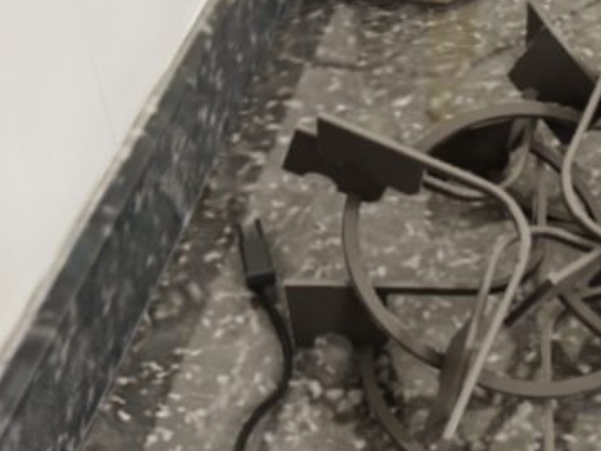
<question>What's the distance to the point at (x=401, y=199) from the camera position? Roughly is fine. Use a full sentence.</question>
<answer>The point at (x=401, y=199) has a depth from the camera of 66 cm.</answer>
<question>Distance of the point at (x=74, y=244) from the lens? Roughly is fine. Use a full sentence.</question>
<answer>The point at (x=74, y=244) has a depth from the camera of 55 cm.</answer>
<question>Tell me how far into the scene the point at (x=306, y=241) sits, measured from the camera. Roughly is fine. Use a full sentence.</question>
<answer>From where the picture was taken, the point at (x=306, y=241) is about 64 cm away.</answer>
<question>depth of the point at (x=439, y=266)
Roughly is fine. Use a full sentence.</question>
<answer>The photo places the point at (x=439, y=266) at a depth of 61 cm.</answer>
<question>What distance separates the point at (x=15, y=284) from the camera? Roughly is fine. Use a full sentence.</question>
<answer>Seen from the camera, the point at (x=15, y=284) lies at a depth of 51 cm.</answer>
<question>The point at (x=34, y=319) vs the point at (x=209, y=286): is the first one farther from the camera? Reply YES or NO.</question>
<answer>NO</answer>
<question>Distance between the point at (x=401, y=199) and the point at (x=34, y=319) please
Roughly is fine. Use a full sentence.</question>
<answer>The point at (x=34, y=319) lies at a distance from the point at (x=401, y=199) of about 23 cm.</answer>
<question>Using depth, how far is the point at (x=209, y=286) from the point at (x=15, y=284)? Roughly is fine. Use a full sentence.</question>
<answer>The straight-line distance between the point at (x=209, y=286) and the point at (x=15, y=284) is 13 cm.</answer>
